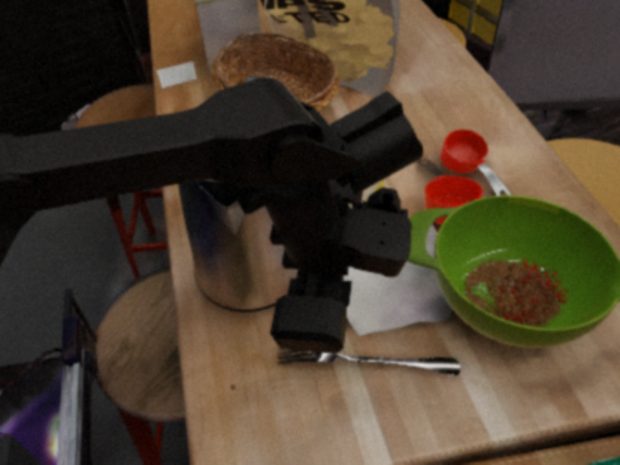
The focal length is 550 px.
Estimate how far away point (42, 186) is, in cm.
34.3
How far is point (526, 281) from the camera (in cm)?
67.1
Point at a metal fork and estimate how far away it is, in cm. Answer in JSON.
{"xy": [450, 367], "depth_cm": 62.0}
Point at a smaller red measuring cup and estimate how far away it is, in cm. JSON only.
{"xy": [463, 153], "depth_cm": 84.2}
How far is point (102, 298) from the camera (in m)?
1.961
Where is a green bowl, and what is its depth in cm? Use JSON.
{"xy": [578, 268], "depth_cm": 64.6}
